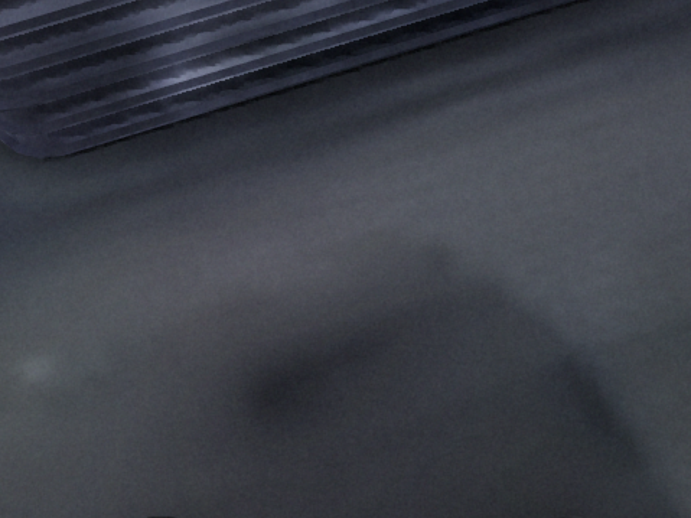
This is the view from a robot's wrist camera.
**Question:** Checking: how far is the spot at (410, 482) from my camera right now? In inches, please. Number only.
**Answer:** 6.2

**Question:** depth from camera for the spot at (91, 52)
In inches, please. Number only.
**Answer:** 6.3

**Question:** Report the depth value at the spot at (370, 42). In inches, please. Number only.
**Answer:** 7.3

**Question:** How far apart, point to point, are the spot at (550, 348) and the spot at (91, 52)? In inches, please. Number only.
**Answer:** 3.7

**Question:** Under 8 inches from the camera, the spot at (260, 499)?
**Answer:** yes

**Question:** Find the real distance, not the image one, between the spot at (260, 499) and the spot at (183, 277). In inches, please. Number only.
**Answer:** 1.7

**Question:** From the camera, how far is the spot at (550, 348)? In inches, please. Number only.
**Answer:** 6.5

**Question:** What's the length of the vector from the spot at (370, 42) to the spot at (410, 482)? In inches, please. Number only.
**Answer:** 3.3

